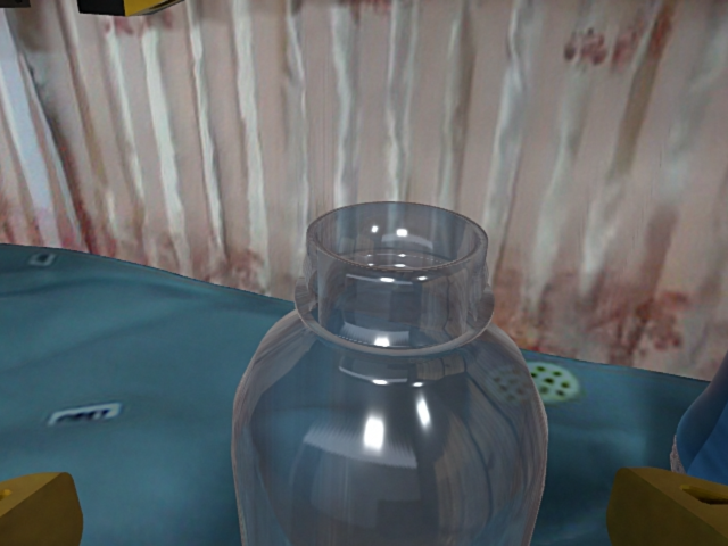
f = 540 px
1. Find the distance between the small clear plastic bottle near column 436, row 413 and the camera.
(1) 0.070 m
(2) 0.133 m
(3) 0.254 m
(4) 0.484 m
1
2. how far away is the surface at column 687, row 524 from the camera in this shot
(1) 0.120 m
(2) 0.046 m
(3) 0.074 m
(4) 0.028 m
3
3. Say how far the small clear plastic bottle near column 436, row 413 is from the surface at column 644, row 493.
(1) 0.039 m
(2) 0.018 m
1
4. From the surface at column 636, row 528, how far is the surface at column 687, row 524 (m)?
0.013 m.
5. does the surface at column 689, row 452 sit further than 0.09 m away from the lens
(1) Yes
(2) No
1
6. Report the depth value at the surface at column 636, row 528.
(1) 0.086 m
(2) 0.184 m
(3) 0.394 m
(4) 0.040 m
1
7. Depth of the surface at column 664, row 542 from the viewer?
(1) 0.079 m
(2) 0.037 m
1
8. The surface at column 615, row 532: more than 0.065 m from the lens or not?
(1) No
(2) Yes
2
